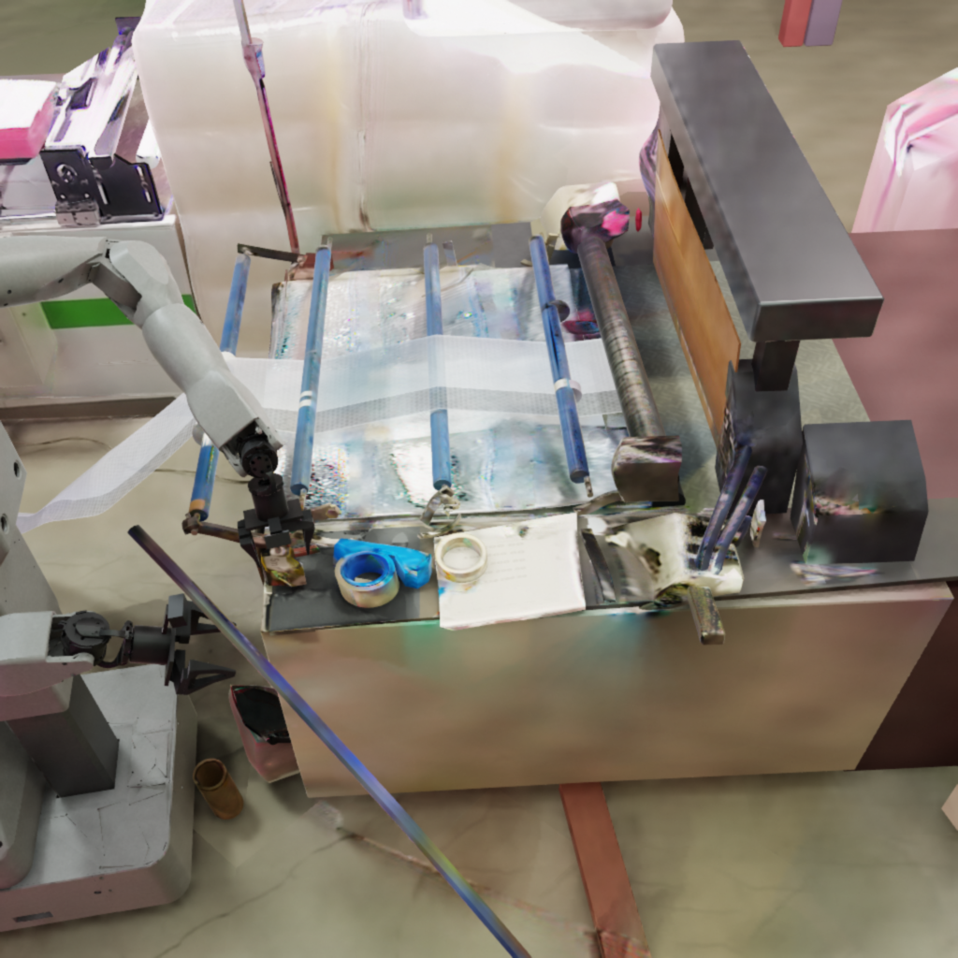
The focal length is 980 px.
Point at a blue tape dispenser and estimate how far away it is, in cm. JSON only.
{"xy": [407, 568], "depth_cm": 176.9}
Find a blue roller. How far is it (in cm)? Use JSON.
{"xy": [301, 481], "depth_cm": 186.2}
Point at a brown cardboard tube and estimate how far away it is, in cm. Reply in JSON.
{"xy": [206, 780], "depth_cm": 228.7}
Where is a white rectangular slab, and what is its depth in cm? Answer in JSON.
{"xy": [527, 589], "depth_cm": 178.1}
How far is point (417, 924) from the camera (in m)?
2.13
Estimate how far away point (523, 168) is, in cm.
271.3
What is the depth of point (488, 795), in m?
2.33
